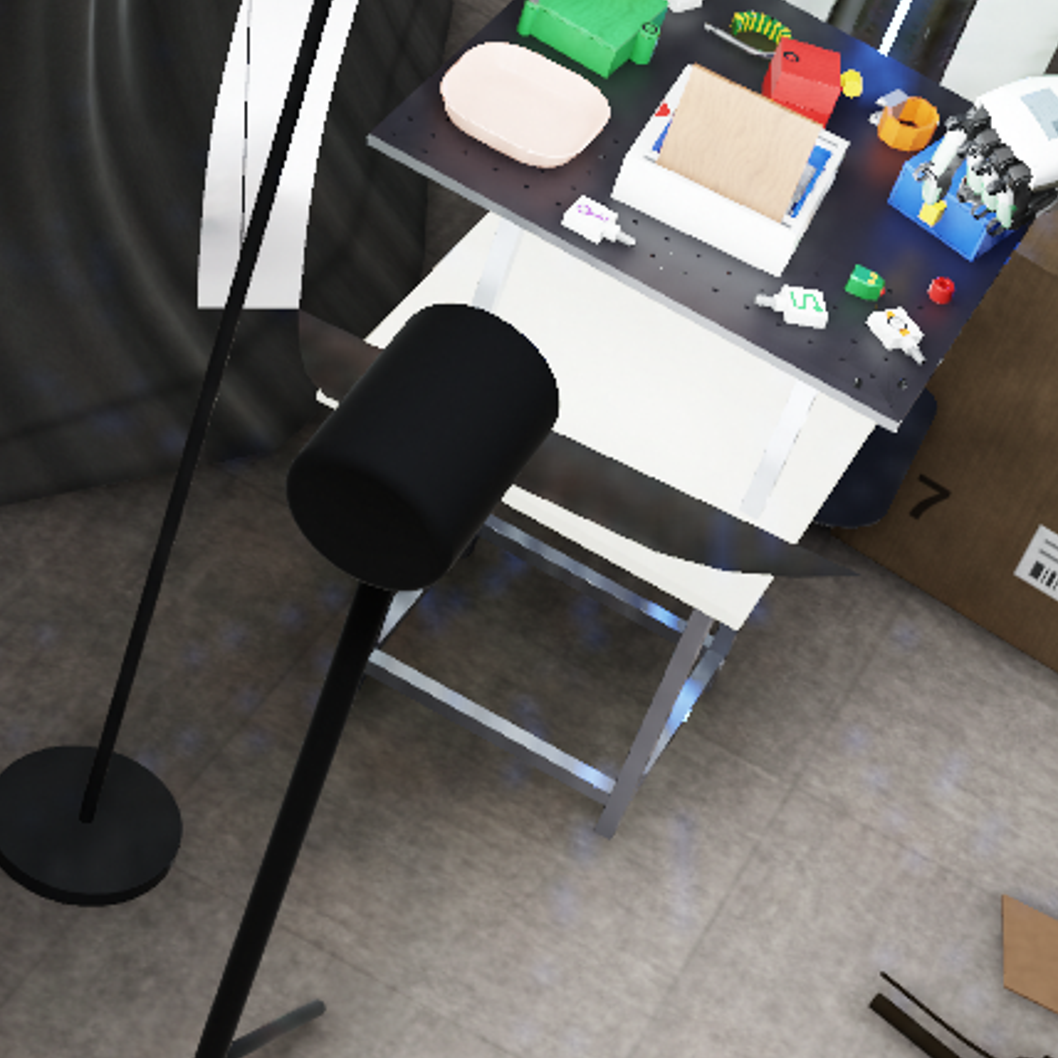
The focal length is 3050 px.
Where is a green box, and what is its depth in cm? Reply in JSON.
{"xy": [596, 38], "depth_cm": 267.6}
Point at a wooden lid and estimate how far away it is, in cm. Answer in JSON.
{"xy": [742, 132], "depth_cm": 251.4}
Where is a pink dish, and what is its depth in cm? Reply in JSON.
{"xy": [530, 124], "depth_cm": 260.2}
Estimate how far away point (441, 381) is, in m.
1.936
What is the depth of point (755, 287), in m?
2.560
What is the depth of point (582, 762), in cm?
307.0
